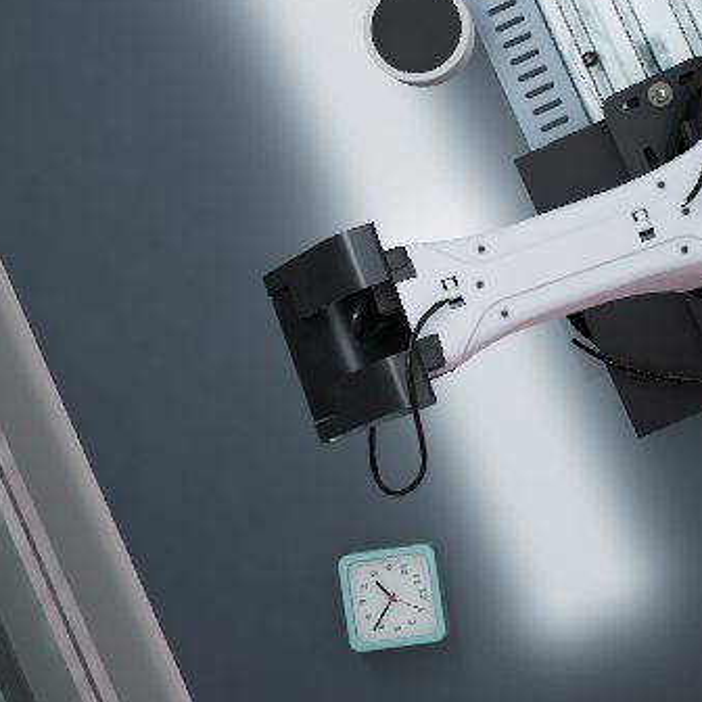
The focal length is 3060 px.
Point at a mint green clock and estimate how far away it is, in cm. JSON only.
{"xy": [385, 604], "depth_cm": 181.6}
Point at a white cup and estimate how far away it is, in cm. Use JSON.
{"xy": [427, 15], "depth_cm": 178.9}
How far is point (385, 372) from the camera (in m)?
1.468
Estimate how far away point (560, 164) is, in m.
1.803
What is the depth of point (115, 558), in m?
0.915
